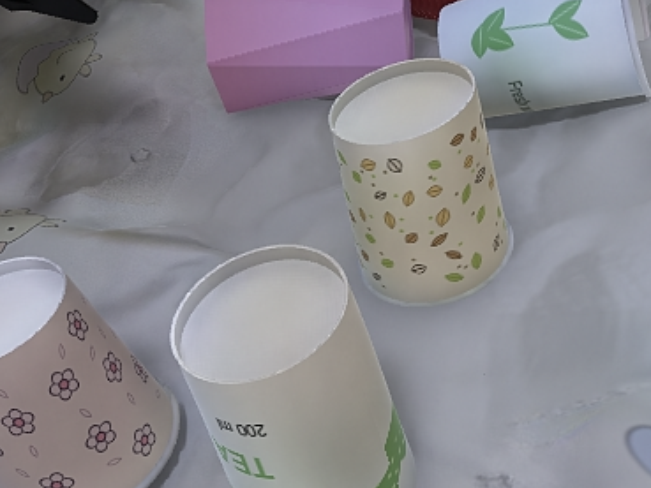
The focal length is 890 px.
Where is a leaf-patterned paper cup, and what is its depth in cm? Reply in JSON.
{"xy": [433, 236], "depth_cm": 31.6}
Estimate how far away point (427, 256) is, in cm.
32.1
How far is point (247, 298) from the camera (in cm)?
24.9
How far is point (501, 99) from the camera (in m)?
0.390
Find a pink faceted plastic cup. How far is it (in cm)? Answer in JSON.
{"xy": [297, 32], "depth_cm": 43.2}
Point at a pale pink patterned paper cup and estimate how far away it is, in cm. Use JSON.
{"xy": [69, 448], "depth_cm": 28.8}
